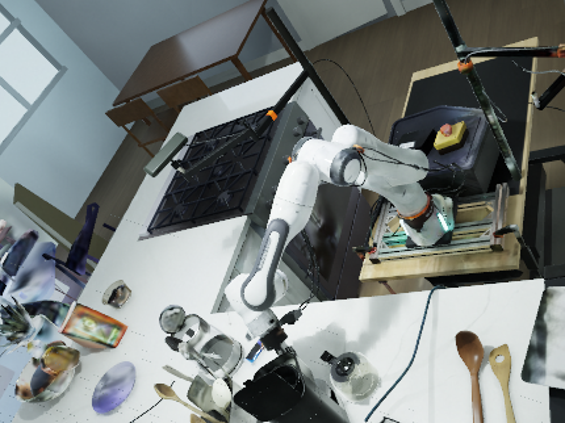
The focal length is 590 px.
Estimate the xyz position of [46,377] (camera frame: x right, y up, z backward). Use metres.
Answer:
(-0.959, -0.681, -2.446)

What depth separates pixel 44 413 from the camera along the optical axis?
8.066 ft

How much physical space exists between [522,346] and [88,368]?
1795 millimetres

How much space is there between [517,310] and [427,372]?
0.971 ft

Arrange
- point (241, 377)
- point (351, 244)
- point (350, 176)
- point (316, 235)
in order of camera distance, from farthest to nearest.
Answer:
point (351, 244) → point (316, 235) → point (241, 377) → point (350, 176)

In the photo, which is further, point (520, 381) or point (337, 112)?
point (337, 112)

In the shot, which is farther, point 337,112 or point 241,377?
point 337,112

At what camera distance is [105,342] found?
8.069ft

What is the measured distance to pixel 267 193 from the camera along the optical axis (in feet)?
8.770

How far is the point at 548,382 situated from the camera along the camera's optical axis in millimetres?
983

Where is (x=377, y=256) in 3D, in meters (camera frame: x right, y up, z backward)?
(0.362, -0.171, -2.189)

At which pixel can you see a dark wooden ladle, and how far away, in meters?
[469, 340], 1.504 meters

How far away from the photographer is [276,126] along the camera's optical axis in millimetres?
2976

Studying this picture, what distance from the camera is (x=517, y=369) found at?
4.637 feet

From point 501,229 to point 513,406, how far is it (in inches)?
27.54

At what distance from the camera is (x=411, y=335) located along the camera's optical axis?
166.8 cm

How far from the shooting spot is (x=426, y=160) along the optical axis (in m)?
1.832

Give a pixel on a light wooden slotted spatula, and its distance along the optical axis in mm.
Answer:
[502, 350], 1467 mm

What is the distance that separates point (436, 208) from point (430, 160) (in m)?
0.191
